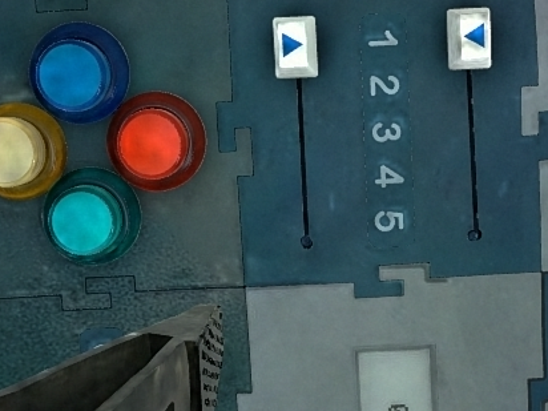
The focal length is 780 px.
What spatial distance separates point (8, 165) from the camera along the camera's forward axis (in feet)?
0.865

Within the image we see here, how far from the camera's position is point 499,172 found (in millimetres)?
257

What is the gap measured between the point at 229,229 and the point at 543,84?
116 mm

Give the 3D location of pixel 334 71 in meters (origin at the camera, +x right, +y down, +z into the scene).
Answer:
(0.020, -0.045, 0.258)

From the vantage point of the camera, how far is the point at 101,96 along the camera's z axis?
0.260 m

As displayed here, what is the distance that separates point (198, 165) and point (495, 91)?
0.102m

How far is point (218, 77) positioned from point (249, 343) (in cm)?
9.1

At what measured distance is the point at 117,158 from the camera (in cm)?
26.6

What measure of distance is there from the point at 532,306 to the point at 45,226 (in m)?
0.166

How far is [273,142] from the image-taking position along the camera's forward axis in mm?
264

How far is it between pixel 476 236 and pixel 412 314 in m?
0.035

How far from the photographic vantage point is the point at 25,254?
277 millimetres

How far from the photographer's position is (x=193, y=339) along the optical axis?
12.6 centimetres

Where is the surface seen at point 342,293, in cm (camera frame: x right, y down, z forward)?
(2.3, 3.0, 26.8)

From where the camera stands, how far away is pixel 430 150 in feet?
0.849

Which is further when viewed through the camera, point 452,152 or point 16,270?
point 16,270

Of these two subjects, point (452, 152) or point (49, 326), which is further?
point (49, 326)

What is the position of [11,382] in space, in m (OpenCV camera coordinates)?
(-0.090, 0.061, 0.284)

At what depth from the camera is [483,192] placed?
259 millimetres
